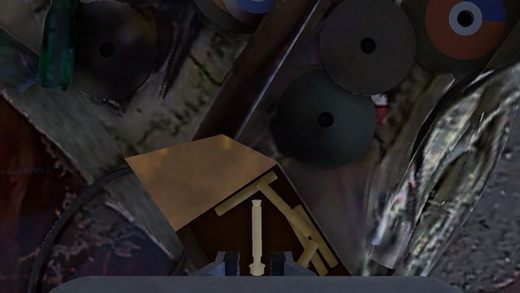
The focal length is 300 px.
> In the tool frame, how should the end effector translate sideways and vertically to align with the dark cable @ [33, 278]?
19.9 centimetres to the left / 4.4 centimetres down.
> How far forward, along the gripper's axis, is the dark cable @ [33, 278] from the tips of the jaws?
Roughly 5.1 centimetres.
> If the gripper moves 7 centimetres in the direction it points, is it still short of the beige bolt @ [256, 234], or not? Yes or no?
No.
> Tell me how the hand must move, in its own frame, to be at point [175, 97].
7.2 centimetres to the left / 11.6 centimetres up / 7.9 centimetres forward.
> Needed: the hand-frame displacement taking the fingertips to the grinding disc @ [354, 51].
8.6 centimetres to the right / 15.4 centimetres up / 7.6 centimetres forward.
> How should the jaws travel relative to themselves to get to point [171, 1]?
7.5 centimetres to the left / 20.0 centimetres up / 9.1 centimetres forward.
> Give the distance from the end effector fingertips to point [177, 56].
Roughly 18.8 centimetres.
